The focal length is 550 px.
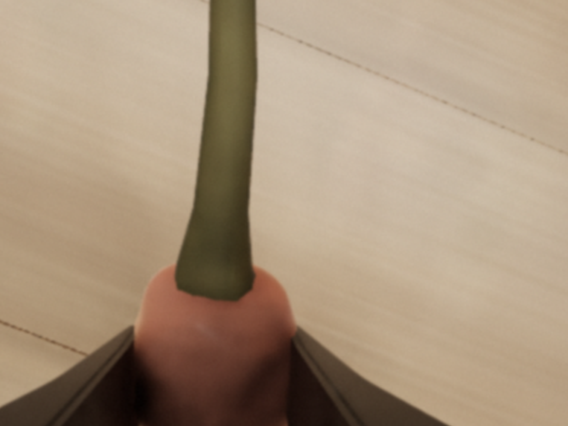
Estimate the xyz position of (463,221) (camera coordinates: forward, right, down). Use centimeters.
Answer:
(22.6, 7.0, 0.3)

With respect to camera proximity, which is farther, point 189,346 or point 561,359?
point 561,359

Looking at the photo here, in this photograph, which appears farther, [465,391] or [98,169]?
[465,391]

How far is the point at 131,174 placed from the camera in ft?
0.696

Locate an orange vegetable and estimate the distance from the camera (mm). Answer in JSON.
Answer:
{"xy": [186, 368], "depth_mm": 93}

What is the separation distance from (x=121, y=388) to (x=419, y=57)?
17.1 centimetres

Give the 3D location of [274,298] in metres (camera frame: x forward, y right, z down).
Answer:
(0.100, -0.002, 0.016)

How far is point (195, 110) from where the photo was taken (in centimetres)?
21.0

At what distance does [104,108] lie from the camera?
20.7 centimetres

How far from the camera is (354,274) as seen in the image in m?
0.226

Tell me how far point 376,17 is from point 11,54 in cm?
13.9

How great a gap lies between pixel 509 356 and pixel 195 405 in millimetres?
179

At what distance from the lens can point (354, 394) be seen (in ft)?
0.236

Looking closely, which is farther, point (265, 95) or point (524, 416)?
point (524, 416)

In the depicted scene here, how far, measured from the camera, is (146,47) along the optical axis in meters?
0.205

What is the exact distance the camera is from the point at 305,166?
0.713 ft

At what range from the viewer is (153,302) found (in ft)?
0.326

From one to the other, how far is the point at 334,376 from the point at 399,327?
15.8cm
